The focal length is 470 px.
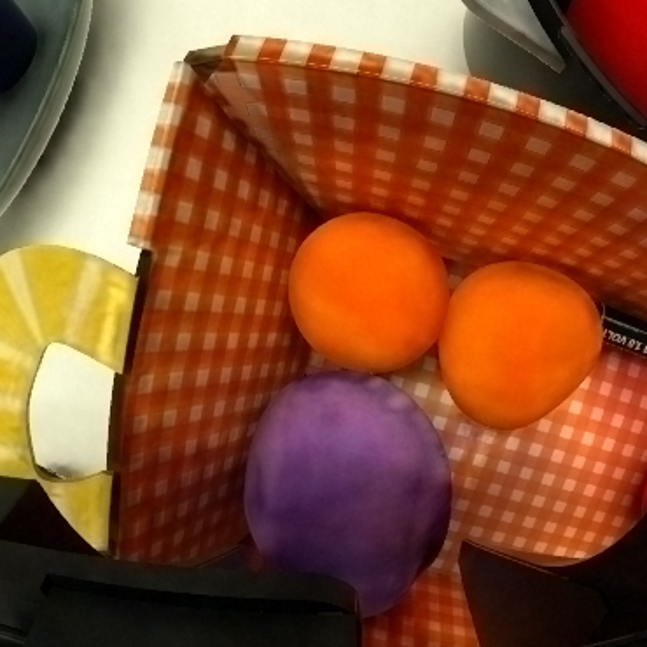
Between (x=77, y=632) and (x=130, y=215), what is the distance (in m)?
0.199

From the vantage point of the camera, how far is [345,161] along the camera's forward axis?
12.0cm

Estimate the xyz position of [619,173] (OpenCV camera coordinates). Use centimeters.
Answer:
(6.3, -3.3, 8.5)

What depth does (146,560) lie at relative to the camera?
120 mm

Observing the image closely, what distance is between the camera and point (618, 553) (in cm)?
5.7

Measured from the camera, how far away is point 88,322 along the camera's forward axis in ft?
0.317

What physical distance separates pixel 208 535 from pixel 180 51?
21.0 centimetres

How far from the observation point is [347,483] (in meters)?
0.129

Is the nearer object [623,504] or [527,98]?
[527,98]

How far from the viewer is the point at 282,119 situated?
107mm

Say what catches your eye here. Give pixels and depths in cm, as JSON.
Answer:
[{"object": "small orange fruit toy", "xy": [497, 364], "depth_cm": 13.1}, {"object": "purple plush vegetable", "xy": [322, 464], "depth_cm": 13.2}]

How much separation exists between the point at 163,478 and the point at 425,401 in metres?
0.103

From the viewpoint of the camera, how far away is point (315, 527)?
123 mm

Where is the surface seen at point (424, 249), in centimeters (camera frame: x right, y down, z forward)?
(3.0, -2.3, 14.0)

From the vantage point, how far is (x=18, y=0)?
0.654 feet

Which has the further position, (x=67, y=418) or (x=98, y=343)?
(x=67, y=418)

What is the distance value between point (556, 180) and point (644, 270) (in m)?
0.050

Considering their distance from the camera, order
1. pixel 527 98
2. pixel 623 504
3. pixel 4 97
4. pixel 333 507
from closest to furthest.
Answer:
1. pixel 527 98
2. pixel 333 507
3. pixel 623 504
4. pixel 4 97
